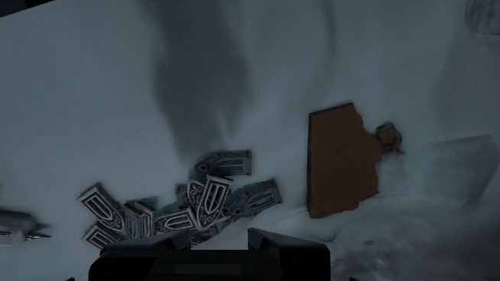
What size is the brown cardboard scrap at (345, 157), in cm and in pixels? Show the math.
True size ~ 15.6 cm
Opposite edges: (345, 103), (345, 210)
Apparent size = 210 - 103 = 107 px
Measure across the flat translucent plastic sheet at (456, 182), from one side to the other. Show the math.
True size ~ 9.4 cm
Opposite edges: (450, 140), (461, 207)
Apparent size = sqrt((461 - 450)**2 + (207 - 140)**2) = 68 px
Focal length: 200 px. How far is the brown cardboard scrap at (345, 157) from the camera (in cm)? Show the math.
Depth = focal length * true size / apparent size = 200 * 15.6 / 107 = 29.2 cm
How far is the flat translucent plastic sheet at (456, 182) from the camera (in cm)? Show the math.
Depth = focal length * true size / apparent size = 200 * 9.4 / 68 = 27.6 cm
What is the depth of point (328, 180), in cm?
28.4
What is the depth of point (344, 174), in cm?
28.3
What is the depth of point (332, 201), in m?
0.29
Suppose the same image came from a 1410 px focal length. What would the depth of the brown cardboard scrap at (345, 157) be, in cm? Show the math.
Depth = focal length * true size / apparent size = 1410 * 15.6 / 107 = 205.6 cm
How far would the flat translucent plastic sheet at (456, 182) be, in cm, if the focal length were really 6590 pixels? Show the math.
Depth = focal length * true size / apparent size = 6590 * 9.4 / 68 = 911.0 cm
